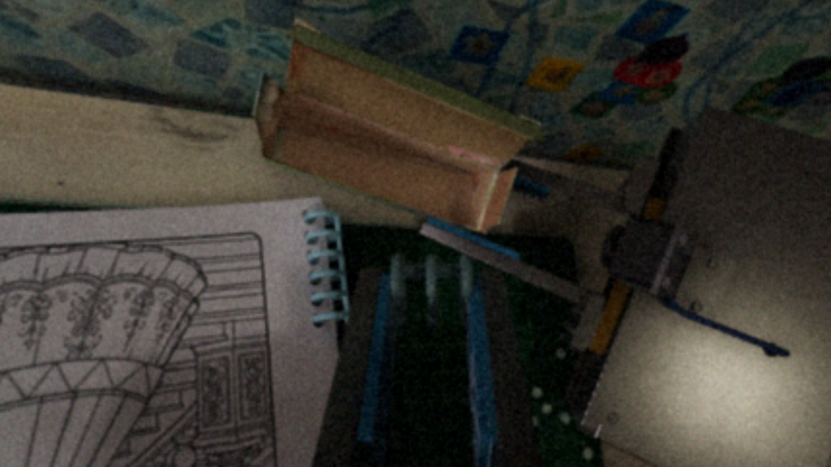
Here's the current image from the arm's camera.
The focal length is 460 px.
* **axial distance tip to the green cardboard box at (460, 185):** 0.122 m
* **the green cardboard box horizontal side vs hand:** right
